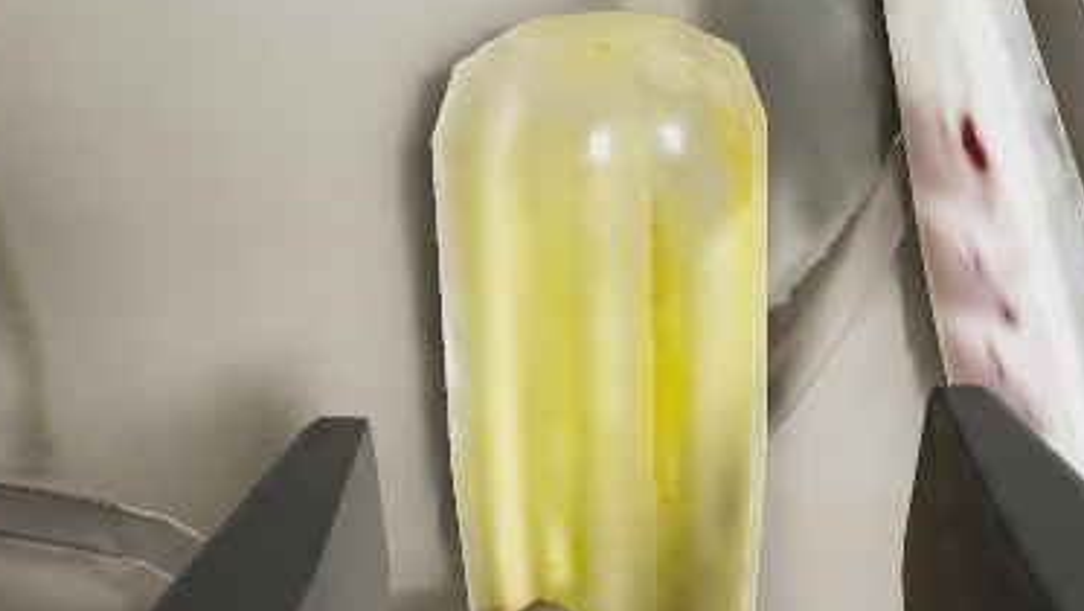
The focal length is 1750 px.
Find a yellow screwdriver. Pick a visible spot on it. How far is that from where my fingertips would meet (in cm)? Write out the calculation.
Where the fingertips would meet: at (643, 489), depth ≈ 9.5 cm
Yellow screwdriver: at (562, 359), depth ≈ 10.1 cm
Forward = object depth - fingertip depth = 10.1 - 9.5 = 0.6 cm
Right of the fingertips ≈ -0.5 cm
Down from the fingertips ≈ -0.7 cm
Distance = √(forward² + right² + down²) = √(0.6² + (-0.5)² + (-0.7)²) = 1.0 cm
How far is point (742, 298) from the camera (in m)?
0.10
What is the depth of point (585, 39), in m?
0.10
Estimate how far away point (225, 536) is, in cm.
7.7
